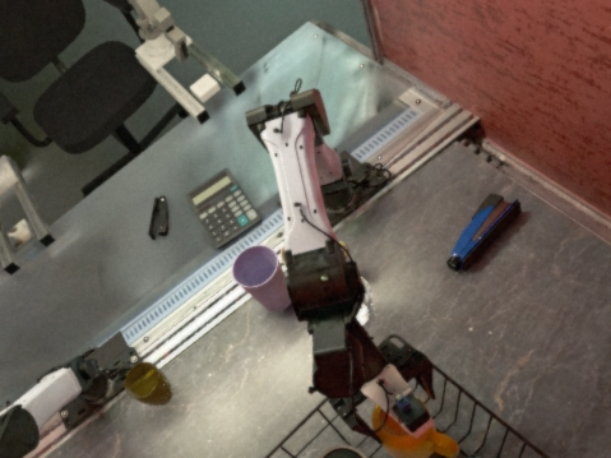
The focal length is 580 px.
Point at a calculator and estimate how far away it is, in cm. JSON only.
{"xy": [220, 220], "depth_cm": 124.0}
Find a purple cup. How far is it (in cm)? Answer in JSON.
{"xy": [262, 276], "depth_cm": 110.2}
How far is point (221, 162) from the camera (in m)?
1.354
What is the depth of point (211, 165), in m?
1.364
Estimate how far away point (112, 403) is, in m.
1.155
